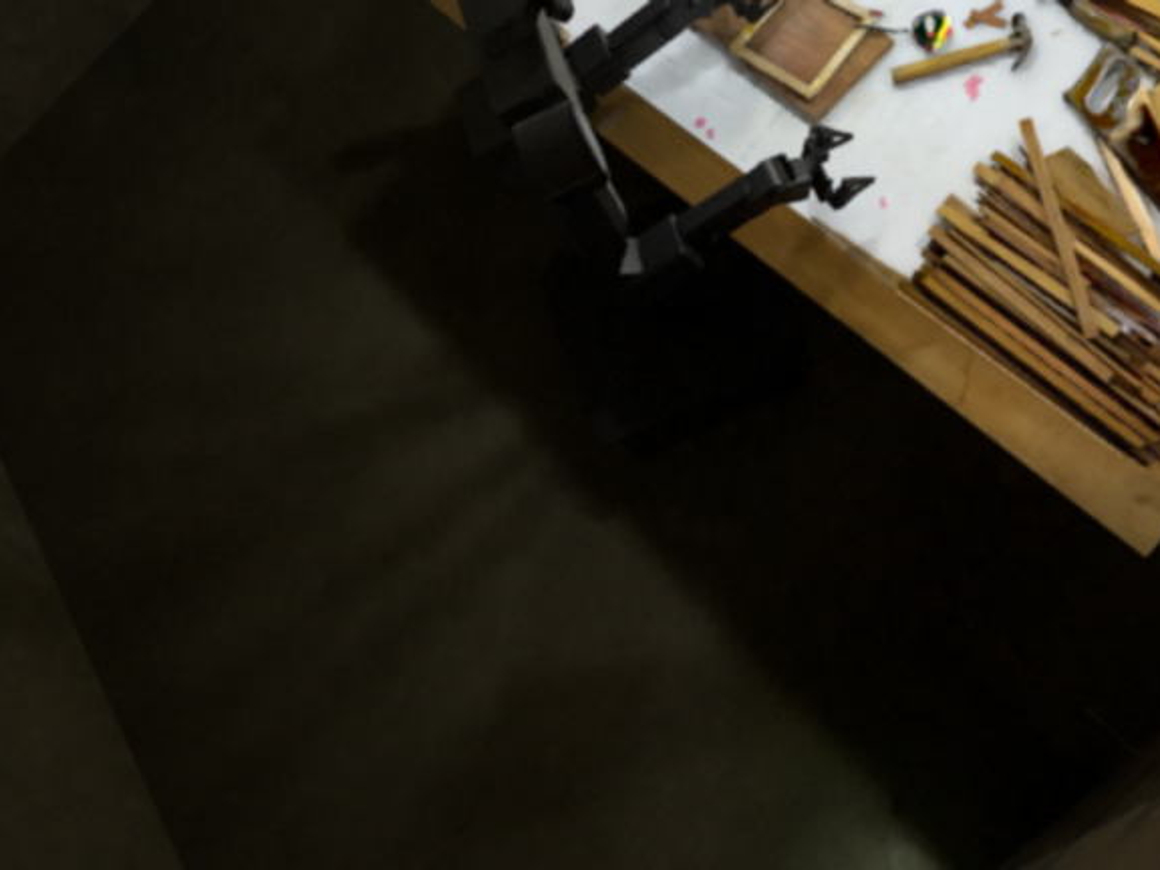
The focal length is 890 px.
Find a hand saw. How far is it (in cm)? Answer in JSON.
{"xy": [1130, 139], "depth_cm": 155.2}
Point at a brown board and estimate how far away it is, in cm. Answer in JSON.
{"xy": [820, 31], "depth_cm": 180.9}
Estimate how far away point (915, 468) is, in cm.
232.9
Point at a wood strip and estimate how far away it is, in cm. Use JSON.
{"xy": [977, 262], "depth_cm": 158.7}
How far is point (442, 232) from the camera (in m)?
3.00
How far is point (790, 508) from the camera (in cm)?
240.7
